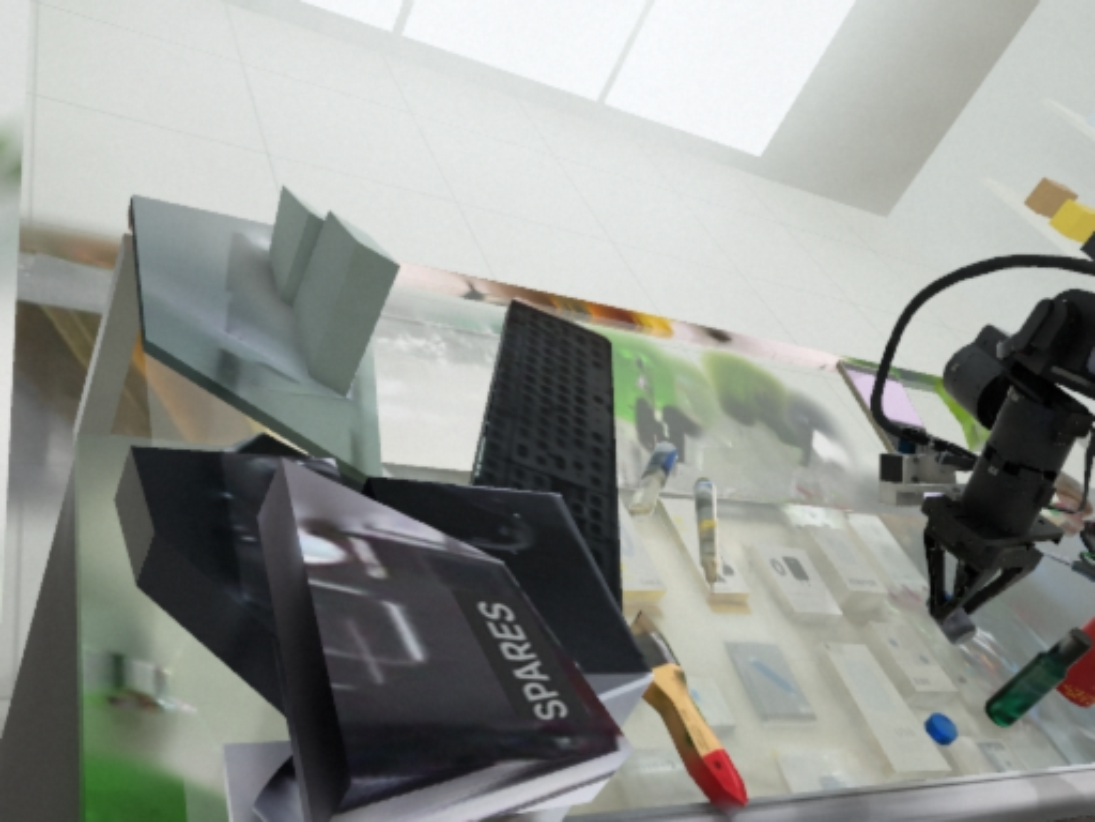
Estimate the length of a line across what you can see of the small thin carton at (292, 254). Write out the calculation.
Real size ≈ 9.1 cm
Opposite edges: (283, 301), (304, 199)
Apparent size = √((304 − 283)² + (301 − 199)²) = 104 px
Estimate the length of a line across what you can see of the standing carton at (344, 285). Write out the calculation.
Real size ≈ 12.8 cm
Opposite edges: (308, 375), (366, 233)
Apparent size = √((366 − 308)² + (375 − 233)²) = 153 px
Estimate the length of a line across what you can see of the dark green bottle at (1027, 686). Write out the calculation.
Real size ≈ 7.7 cm
Opposite edges: (991, 719), (1054, 663)
Apparent size = √((1054 − 991)² + (719 − 663)²) = 84 px
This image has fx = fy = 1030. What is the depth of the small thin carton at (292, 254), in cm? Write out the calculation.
Distance from the camera = focal length × real size / apparent size = 1030 × 9.1 / 104 = 90.1 cm
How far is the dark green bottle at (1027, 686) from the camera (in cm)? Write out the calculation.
Distance from the camera = focal length × real size / apparent size = 1030 × 7.7 / 84 = 94.4 cm
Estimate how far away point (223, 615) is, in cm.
48.8
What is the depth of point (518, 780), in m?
0.402
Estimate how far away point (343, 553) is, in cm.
43.6
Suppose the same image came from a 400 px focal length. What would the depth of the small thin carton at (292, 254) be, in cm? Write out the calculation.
Distance from the camera = focal length × real size / apparent size = 400 × 9.1 / 104 = 35.0 cm
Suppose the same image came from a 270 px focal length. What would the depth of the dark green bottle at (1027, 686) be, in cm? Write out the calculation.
Distance from the camera = focal length × real size / apparent size = 270 × 7.7 / 84 = 24.8 cm
